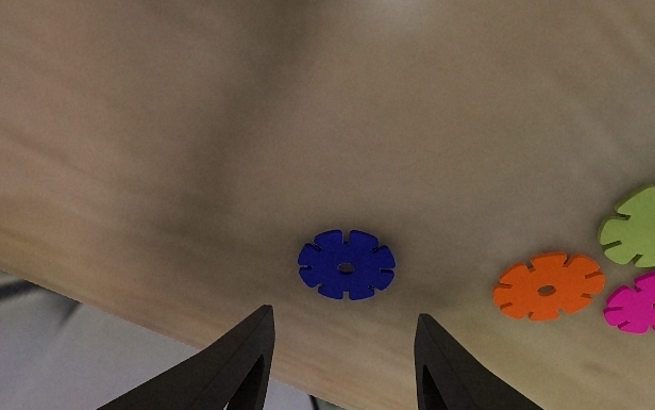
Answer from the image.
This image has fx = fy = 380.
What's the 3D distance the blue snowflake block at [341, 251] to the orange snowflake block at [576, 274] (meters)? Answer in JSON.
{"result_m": 0.074}
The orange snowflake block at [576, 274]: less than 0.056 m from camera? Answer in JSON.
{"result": false}
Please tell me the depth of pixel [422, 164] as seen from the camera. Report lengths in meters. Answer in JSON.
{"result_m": 0.104}
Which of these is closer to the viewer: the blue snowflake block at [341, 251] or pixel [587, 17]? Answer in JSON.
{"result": "pixel [587, 17]"}
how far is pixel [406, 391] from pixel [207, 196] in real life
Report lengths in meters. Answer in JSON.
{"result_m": 0.136}
